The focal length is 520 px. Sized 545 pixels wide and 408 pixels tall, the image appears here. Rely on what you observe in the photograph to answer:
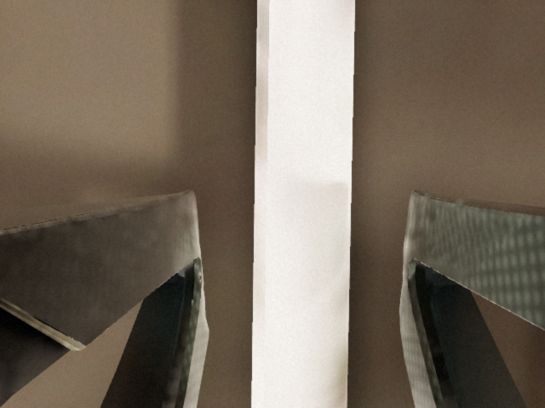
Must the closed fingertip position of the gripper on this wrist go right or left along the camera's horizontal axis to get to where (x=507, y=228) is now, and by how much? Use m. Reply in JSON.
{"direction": "right", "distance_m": 0.017}

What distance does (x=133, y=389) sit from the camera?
0.063m

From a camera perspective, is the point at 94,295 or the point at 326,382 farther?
the point at 326,382

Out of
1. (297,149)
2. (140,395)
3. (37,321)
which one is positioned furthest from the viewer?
(297,149)

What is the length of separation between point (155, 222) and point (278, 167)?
3.8 centimetres

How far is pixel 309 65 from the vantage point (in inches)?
3.11

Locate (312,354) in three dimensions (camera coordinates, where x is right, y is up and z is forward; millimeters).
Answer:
(8, -28, 98)

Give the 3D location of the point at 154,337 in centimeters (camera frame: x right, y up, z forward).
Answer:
(-1.5, -1.7, 6.8)

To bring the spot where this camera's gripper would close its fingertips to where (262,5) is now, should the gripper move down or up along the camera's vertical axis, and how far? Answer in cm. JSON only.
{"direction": "up", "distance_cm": 3.5}

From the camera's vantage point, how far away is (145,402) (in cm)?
6.2

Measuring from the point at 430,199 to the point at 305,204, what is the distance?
0.025 m

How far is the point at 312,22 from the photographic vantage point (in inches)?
3.03

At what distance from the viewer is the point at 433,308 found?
0.071m

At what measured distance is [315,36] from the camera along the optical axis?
78 mm

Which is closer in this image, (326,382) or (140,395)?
(140,395)

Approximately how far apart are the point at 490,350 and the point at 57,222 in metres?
0.056

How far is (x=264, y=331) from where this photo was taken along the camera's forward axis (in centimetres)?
10.0

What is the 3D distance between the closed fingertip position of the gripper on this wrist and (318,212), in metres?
0.008

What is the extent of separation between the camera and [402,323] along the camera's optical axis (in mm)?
76

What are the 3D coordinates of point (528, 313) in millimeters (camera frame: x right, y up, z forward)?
(21, -9, 42)

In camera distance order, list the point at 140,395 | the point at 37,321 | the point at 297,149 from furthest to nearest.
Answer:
the point at 297,149 → the point at 140,395 → the point at 37,321

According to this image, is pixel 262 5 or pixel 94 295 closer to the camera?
pixel 94 295

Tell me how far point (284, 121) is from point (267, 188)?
0.040ft

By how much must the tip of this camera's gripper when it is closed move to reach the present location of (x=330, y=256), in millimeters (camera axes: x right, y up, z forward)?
(6, -5, 10)

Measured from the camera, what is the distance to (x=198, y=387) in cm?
7.2

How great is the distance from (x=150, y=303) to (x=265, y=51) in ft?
0.138
